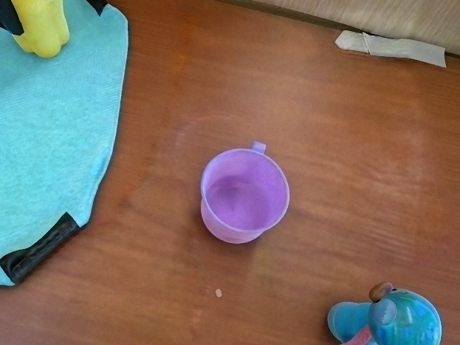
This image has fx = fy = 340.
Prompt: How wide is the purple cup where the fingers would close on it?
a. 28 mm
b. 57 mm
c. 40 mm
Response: b

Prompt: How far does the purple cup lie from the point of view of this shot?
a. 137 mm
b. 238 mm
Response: b

